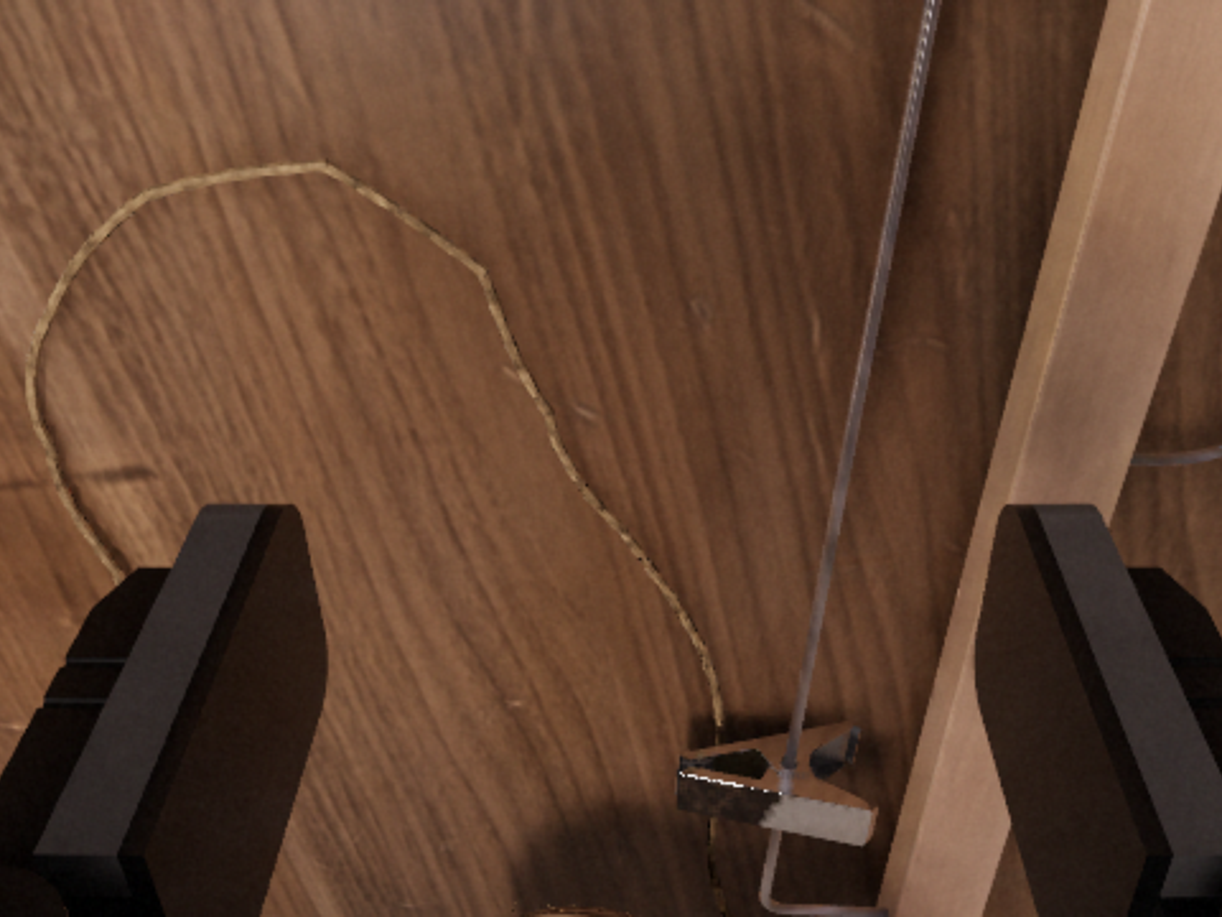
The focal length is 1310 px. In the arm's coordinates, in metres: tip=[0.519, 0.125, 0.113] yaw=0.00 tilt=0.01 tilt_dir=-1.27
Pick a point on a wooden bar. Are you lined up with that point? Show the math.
Wooden bar: at (1080, 406)
Spot straight below the gripper: (653, 26)
Error right in the picture ≈ 0.086 m
Error up in the picture ≈ -0.070 m
Picture right, in the arm's axes = (cos(yaw), sin(yaw)) = (cos(0.00), sin(0.00)) = (1.000, 0.000)
Picture up, in the arm's axes = (-sin(yaw), cos(yaw)) = (0.000, 1.000)
Move = error right × picture right + error up × picture up = 0.086 × (1.000, 0.000) + (-0.070) × (0.000, 1.000) = (0.086, -0.070) m
New position = tip + move = (0.519, 0.125) + (0.086, -0.070) = (0.605, 0.055) m
Length of the move = √(0.086² + (-0.070)²) = 0.111 m
Lined up (within 0.02 m)? 0.111 ≥ 0.02, so no
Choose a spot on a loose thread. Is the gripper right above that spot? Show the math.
Loose thread: at (561, 452)
Spot straight below the gripper: (653, 26)
Error right in the picture ≈ -0.020 m
Error up in the picture ≈ -0.092 m
Picture right, in the arm's axes = (cos(yaw), sin(yaw)) = (cos(0.00), sin(0.00)) = (1.000, 0.000)
Picture up, in the arm's axes = (-sin(yaw), cos(yaw)) = (0.000, 1.000)
Move = error right × picture right + error up × picture up = -0.020 × (1.000, 0.000) + (-0.092) × (0.000, 1.000) = (-0.020, -0.092) m
New position = tip + move = (0.519, 0.125) + (-0.020, -0.092) = (0.499, 0.033) m
Length of the move = √((-0.020)² + (-0.092)²) = 0.094 m
Lined up (within 0.02 m)? 0.094 ≥ 0.02, so no
